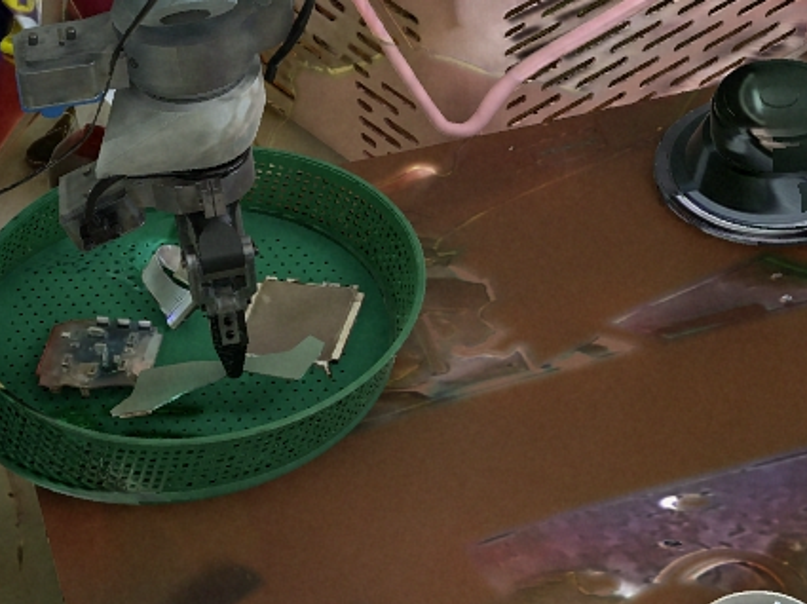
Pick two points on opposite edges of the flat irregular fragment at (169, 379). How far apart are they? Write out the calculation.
True size ≈ 6.2 cm
Opposite edges: (117, 404), (212, 360)
Apparent size = √((212 - 117)² + (404 - 360)²) = 105 px
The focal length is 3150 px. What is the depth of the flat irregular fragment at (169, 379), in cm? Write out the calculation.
Depth = focal length × true size / apparent size = 3150 × 6.2 / 105 = 186.0 cm
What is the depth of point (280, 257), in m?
1.94
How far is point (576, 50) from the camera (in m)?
2.18
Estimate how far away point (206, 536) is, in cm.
176.2
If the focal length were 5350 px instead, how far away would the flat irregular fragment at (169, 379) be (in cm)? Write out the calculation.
Depth = focal length × true size / apparent size = 5350 × 6.2 / 105 = 315.9 cm
